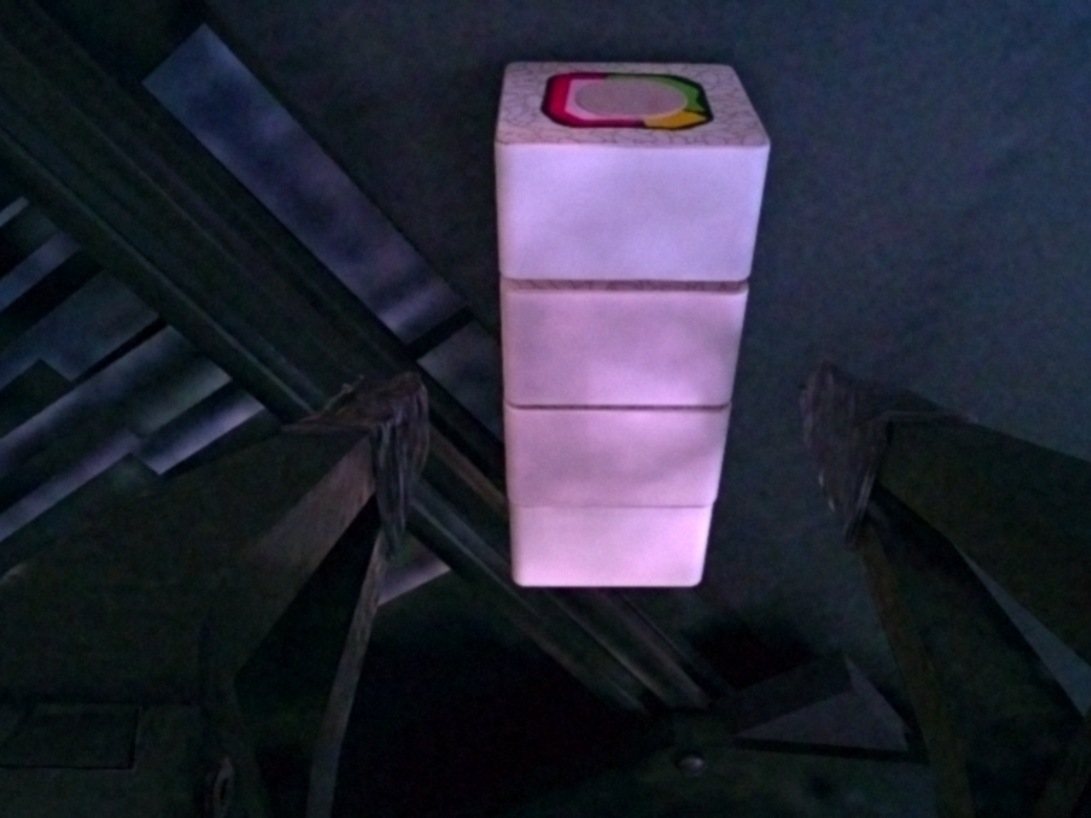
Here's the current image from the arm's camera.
Q: Tell me the distance from the viewpoint to the white block at [678, 145].
A: 120 millimetres.
Q: Jaw opening for the white block at [678, 145]?
A: 37 millimetres.
Q: Let me know the depth of the white segmented block at [564, 469].
A: 154 millimetres.
